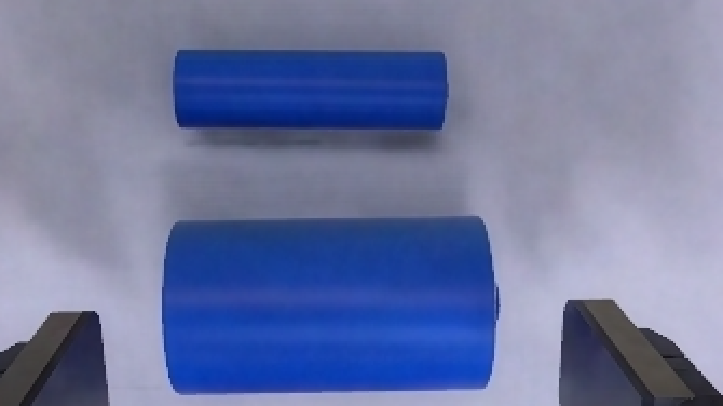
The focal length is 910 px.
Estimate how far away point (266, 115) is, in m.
0.165
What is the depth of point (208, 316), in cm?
15.7
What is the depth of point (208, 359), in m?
0.159
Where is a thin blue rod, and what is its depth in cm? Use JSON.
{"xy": [419, 83], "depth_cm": 16.3}
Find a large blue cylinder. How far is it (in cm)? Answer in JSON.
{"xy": [357, 335], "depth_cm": 15.7}
